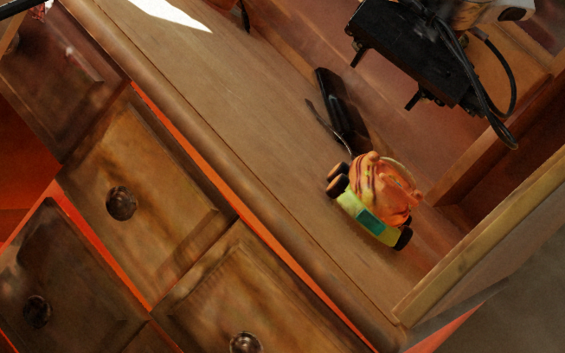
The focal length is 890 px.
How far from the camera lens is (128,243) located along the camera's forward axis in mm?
870

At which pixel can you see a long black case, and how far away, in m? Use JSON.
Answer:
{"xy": [356, 132], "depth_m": 1.121}

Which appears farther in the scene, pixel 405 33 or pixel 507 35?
pixel 507 35

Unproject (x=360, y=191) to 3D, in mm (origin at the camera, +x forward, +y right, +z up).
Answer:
(876, 76, -15)

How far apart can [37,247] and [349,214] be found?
1.061 feet

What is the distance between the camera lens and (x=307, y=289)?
0.785 m

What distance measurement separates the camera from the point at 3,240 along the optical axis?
106.2 cm

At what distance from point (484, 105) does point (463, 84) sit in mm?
52

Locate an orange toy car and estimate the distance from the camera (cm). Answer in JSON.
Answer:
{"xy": [388, 202], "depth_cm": 87.0}

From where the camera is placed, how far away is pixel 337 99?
1.190 metres

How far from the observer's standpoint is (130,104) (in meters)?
0.870

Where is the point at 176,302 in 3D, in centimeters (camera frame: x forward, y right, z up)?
(84.1, -10.0, -11.9)

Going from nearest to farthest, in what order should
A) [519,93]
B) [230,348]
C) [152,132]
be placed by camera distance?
[230,348]
[152,132]
[519,93]

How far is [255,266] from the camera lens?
2.620ft

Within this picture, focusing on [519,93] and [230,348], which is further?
[519,93]

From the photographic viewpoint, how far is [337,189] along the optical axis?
2.927 feet

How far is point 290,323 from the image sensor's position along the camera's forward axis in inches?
30.92

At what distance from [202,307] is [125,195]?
0.128m

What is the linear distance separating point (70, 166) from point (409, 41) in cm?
36.2
